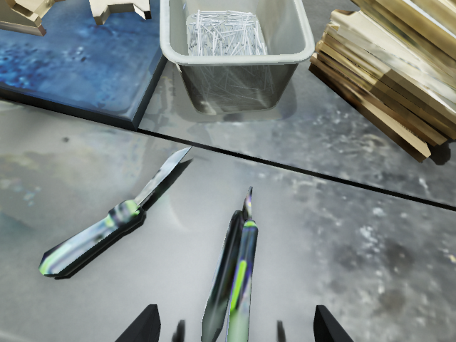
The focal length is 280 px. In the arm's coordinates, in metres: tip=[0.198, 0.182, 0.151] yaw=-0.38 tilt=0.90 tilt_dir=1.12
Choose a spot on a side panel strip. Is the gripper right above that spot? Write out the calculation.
Side panel strip: pixel (403, 8)
Going straight down, the gripper lands at: (228, 309)
Offset right in the picture ≈ 0.131 m
Offset up in the picture ≈ 0.215 m
Picture right, in the arm's axes = (cos(yaw), sin(yaw)) = (cos(-0.38), sin(-0.38)) = (0.929, -0.371)
Picture up, in the arm's axes = (-sin(yaw), cos(yaw)) = (0.371, 0.929)
Move = offset right · picture right + offset up · picture up = 0.131 · (0.929, -0.371) + 0.215 · (0.371, 0.929) = (0.201, 0.151) m
New position = tip + move = (0.198, 0.182) + (0.201, 0.151) = (0.399, 0.333) m
Distance to move = √(0.201² + 0.151²) = 0.251 m
Lined up (within 0.02 m)? 0.251 ≥ 0.02, so no
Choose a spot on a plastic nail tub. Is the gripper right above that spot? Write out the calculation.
Plastic nail tub: pixel (229, 76)
Going straight down, the gripper lands at: (228, 309)
Offset right in the picture ≈ -0.005 m
Offset up in the picture ≈ 0.175 m
Picture right, in the arm's axes = (cos(yaw), sin(yaw)) = (cos(-0.38), sin(-0.38)) = (0.929, -0.371)
Picture up, in the arm's axes = (-sin(yaw), cos(yaw)) = (0.371, 0.929)
Move = offset right · picture right + offset up · picture up = -0.005 · (0.929, -0.371) + 0.175 · (0.371, 0.929) = (0.060, 0.164) m
New position = tip + move = (0.198, 0.182) + (0.060, 0.164) = (0.258, 0.346) m
Distance to move = √(0.060² + 0.164²) = 0.175 m
Lined up (within 0.02 m)? 0.175 ≥ 0.02, so no
